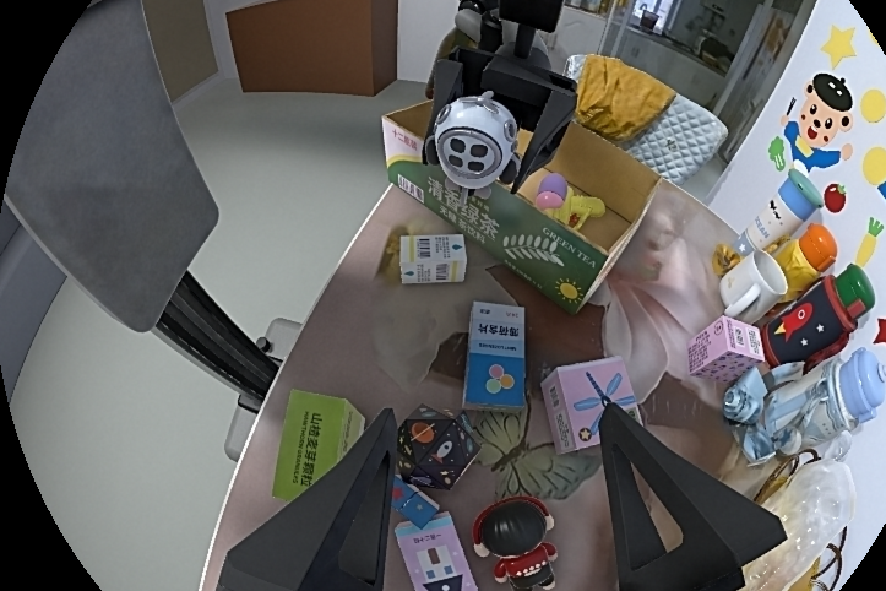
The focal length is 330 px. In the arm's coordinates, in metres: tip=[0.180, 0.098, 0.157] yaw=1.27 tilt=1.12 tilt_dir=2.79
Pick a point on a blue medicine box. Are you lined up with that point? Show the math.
Blue medicine box: at (503, 330)
Spot straight below the gripper: (467, 450)
Gap right in the image ≈ 0.035 m
Gap up in the image ≈ 0.110 m
Image right, in the arm's axes = (cos(yaw), sin(yaw)) = (cos(1.27), sin(1.27)) = (0.296, 0.955)
Image up, in the arm's axes = (-sin(yaw), cos(yaw)) = (-0.955, 0.296)
Move = gap right · image right + gap up · image up = 0.035 · (0.296, 0.955) + 0.110 · (-0.955, 0.296) = (-0.095, 0.066) m
Goal = tip + move = (0.180, 0.098) + (-0.095, 0.066) = (0.085, 0.164) m
Length of the move = √((-0.095)² + 0.066²) = 0.116 m
Lined up (within 0.02 m)? 0.116 ≥ 0.02, so no
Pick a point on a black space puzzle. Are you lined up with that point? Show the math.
Black space puzzle: at (436, 433)
Spot straight below the gripper: (467, 450)
Gap right in the image ≈ -0.022 m
Gap up in the image ≈ 0.010 m
Image right, in the arm's axes = (cos(yaw), sin(yaw)) = (cos(1.27), sin(1.27)) = (0.296, 0.955)
Image up, in the arm's axes = (-sin(yaw), cos(yaw)) = (-0.955, 0.296)
Move = gap right · image right + gap up · image up = -0.022 · (0.296, 0.955) + 0.010 · (-0.955, 0.296) = (-0.016, -0.018) m
Goal = tip + move = (0.180, 0.098) + (-0.016, -0.018) = (0.164, 0.080) m
Length of the move = √((-0.016)² + (-0.018)²) = 0.024 m
Lined up (within 0.02 m)? 0.024 ≥ 0.02, so no
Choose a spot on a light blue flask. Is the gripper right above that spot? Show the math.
Light blue flask: at (813, 412)
Spot straight below the gripper: (467, 450)
Gap right in the image ≈ 0.379 m
Gap up in the image ≈ -0.025 m (measured in the arm's xy plane; from this camera angle, the point appears above the landing spot)
Image right, in the arm's axes = (cos(yaw), sin(yaw)) = (cos(1.27), sin(1.27)) = (0.296, 0.955)
Image up, in the arm's axes = (-sin(yaw), cos(yaw)) = (-0.955, 0.296)
Move = gap right · image right + gap up · image up = 0.379 · (0.296, 0.955) + (-0.025) · (-0.955, 0.296) = (0.136, 0.355) m
Goal = tip + move = (0.180, 0.098) + (0.136, 0.355) = (0.316, 0.453) m
Length of the move = √(0.136² + 0.355²) = 0.380 m
Lined up (within 0.02 m)? 0.380 ≥ 0.02, so no
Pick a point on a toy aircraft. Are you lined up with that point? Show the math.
Toy aircraft: at (473, 130)
Spot straight below the gripper: (467, 450)
Gap right in the image ≈ -0.013 m
Gap up in the image ≈ 0.134 m
Image right, in the arm's axes = (cos(yaw), sin(yaw)) = (cos(1.27), sin(1.27)) = (0.296, 0.955)
Image up, in the arm's axes = (-sin(yaw), cos(yaw)) = (-0.955, 0.296)
Move = gap right · image right + gap up · image up = -0.013 · (0.296, 0.955) + 0.134 · (-0.955, 0.296) = (-0.132, 0.027) m
Goal = tip + move = (0.180, 0.098) + (-0.132, 0.027) = (0.048, 0.125) m
Length of the move = √((-0.132)² + 0.027²) = 0.135 m
Lined up (within 0.02 m)? 0.135 ≥ 0.02, so no
